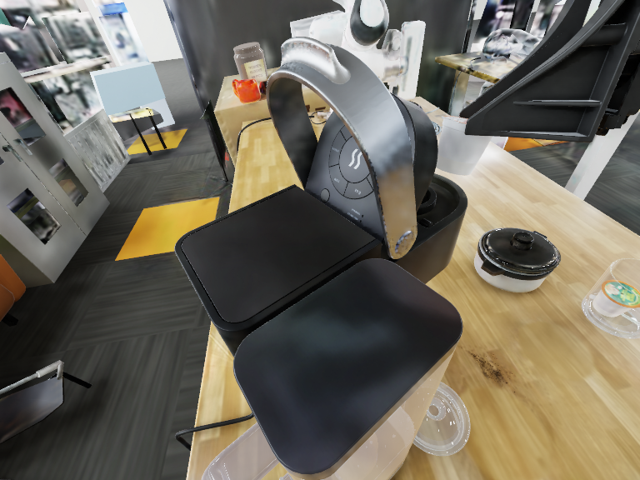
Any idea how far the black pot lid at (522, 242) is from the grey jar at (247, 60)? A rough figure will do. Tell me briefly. That's roughly 163 cm.
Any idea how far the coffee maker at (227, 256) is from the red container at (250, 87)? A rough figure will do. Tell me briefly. That's roughly 138 cm.
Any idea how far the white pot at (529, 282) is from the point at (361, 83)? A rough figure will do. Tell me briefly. That's roughly 51 cm.
